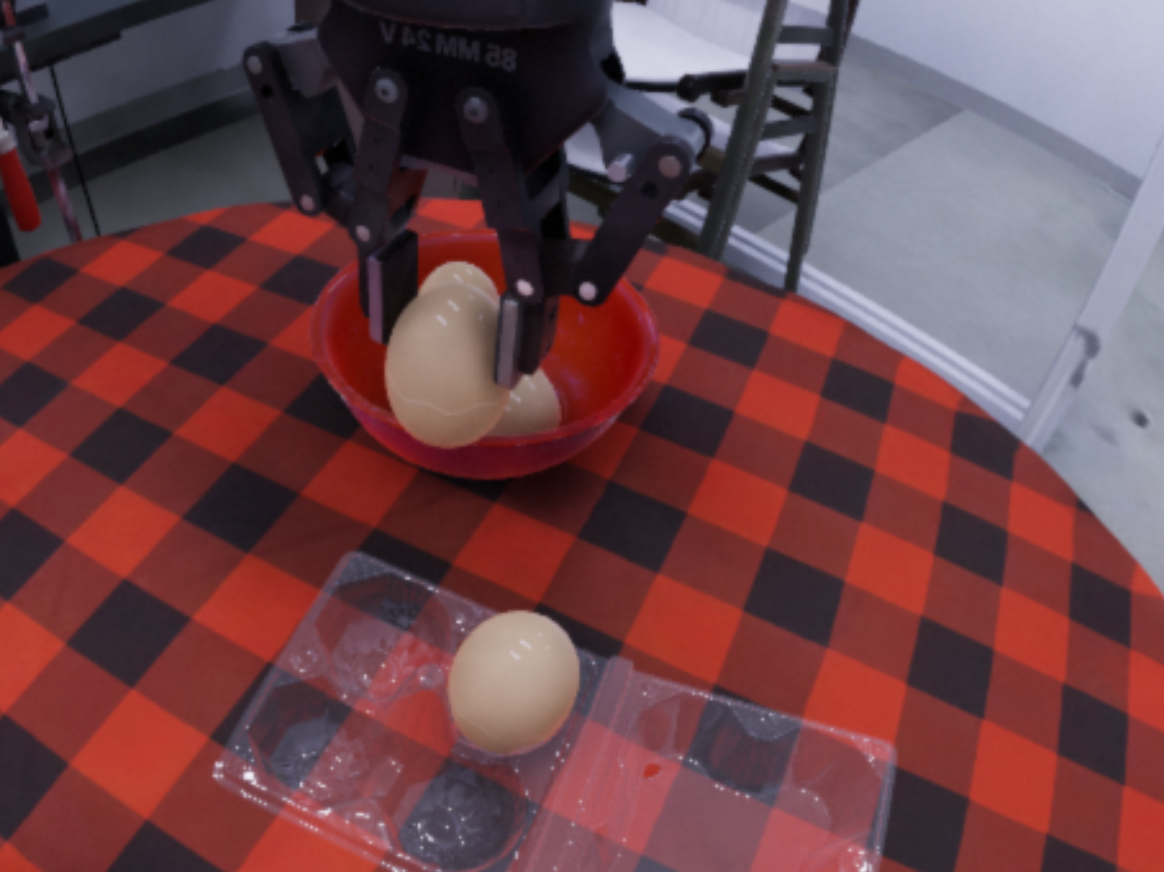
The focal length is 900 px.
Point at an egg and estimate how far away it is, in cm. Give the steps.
Pixel: (424, 385)
Edge pixels: (435, 287), (454, 445)
Apparent size = sqrt((454 - 435)^2 + (445 - 287)^2) = 159 px
Physical size: about 5.5 cm
Distance = focal length * physical size / apparent size = 900 * 5.5 / 159 = 31.1 cm
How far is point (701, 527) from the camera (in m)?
0.402
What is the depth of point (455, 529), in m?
0.399
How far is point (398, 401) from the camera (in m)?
0.298
